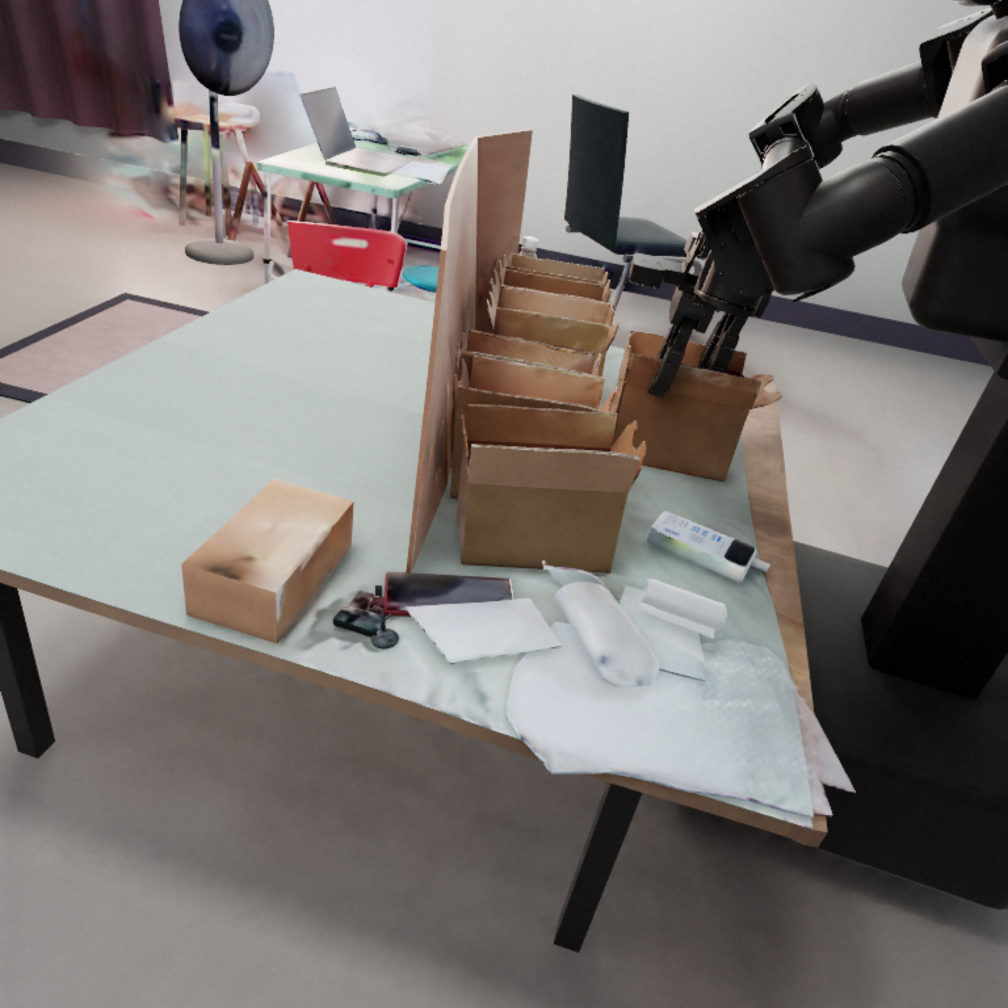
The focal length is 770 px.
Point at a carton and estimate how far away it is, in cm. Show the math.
Pixel: (538, 478)
Endpoints: (459, 483), (628, 493)
Span in pixels = sqrt((628 - 459)^2 + (493 - 483)^2) = 169 px
Actual span: about 22.1 cm
Distance = focal length * actual span / span in pixels = 770 * 22.1 / 169 = 100.7 cm
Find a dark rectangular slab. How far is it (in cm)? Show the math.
Pixel: (496, 589)
Endpoints: (384, 593), (502, 600)
Span in pixels = sqrt((502 - 384)^2 + (600 - 593)^2) = 118 px
Actual span: about 14.6 cm
Distance = focal length * actual span / span in pixels = 770 * 14.6 / 118 = 95.3 cm
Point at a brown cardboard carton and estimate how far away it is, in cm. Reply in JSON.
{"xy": [257, 558], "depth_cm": 85.5}
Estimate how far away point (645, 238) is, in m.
2.96
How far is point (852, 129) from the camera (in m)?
1.31
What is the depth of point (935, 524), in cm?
120.9
